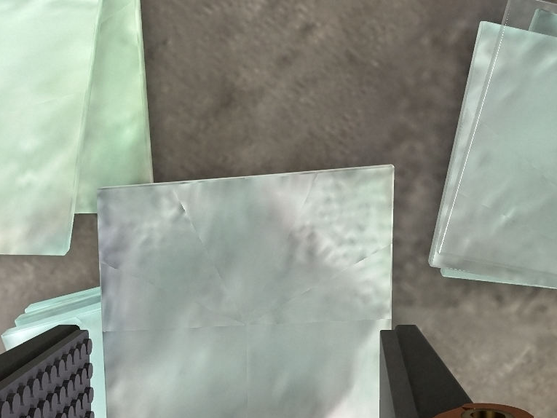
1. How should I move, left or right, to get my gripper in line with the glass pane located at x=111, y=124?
left
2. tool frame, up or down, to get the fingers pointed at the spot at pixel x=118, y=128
up
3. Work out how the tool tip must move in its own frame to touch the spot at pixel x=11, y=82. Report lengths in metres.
left 0.05 m, up 0.06 m, forward 0.02 m
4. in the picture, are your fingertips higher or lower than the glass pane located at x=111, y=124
lower
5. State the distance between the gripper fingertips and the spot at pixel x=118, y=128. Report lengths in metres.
approximately 0.07 m
